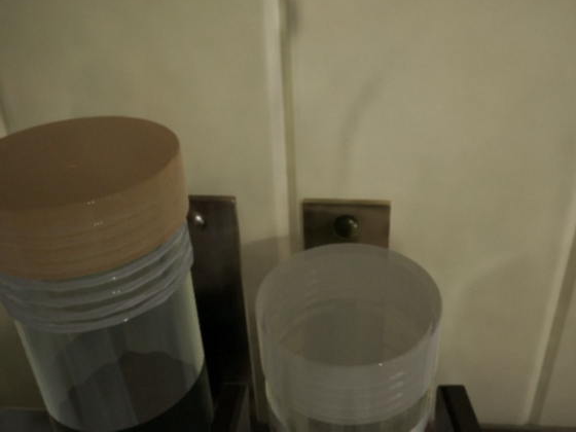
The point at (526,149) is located 3.4in from the end effector's fingertips.
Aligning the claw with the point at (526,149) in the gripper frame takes 2.0in to the right and 2.7in up.
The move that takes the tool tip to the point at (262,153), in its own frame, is 0.9in to the left, 2.6in up and 0.9in forward.
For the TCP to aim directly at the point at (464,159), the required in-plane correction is 1.3in to the right and 2.5in up.
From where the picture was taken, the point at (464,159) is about 6.3in away.
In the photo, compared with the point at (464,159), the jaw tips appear lower.
